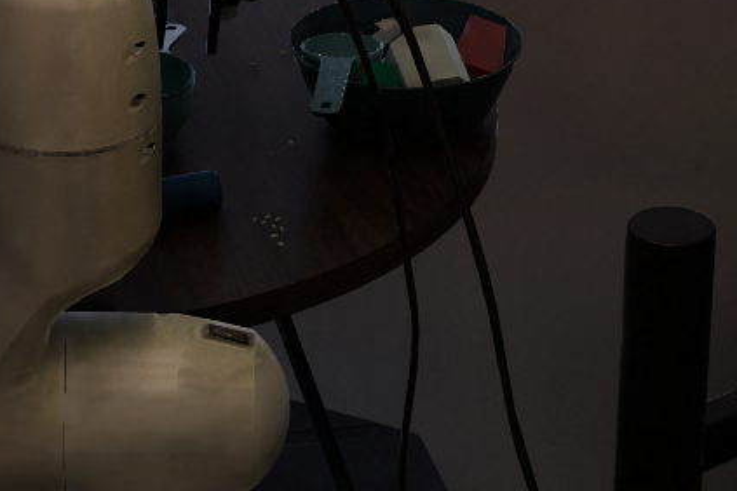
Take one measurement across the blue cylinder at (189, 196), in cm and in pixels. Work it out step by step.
Physical span ≈ 3.0 cm
Opposite edges: (186, 174), (193, 215)
Span in pixels = √((193 - 186)² + (215 - 174)²) = 42 px
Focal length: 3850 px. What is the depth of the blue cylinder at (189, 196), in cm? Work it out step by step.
Depth = focal length · physical span / span in pixels = 3850 · 3.0 / 42 = 275.0 cm
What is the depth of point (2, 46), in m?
2.078
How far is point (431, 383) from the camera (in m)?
3.949
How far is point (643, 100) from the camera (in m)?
3.822
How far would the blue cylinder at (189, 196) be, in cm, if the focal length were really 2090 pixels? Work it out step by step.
Depth = focal length · physical span / span in pixels = 2090 · 3.0 / 42 = 149.3 cm
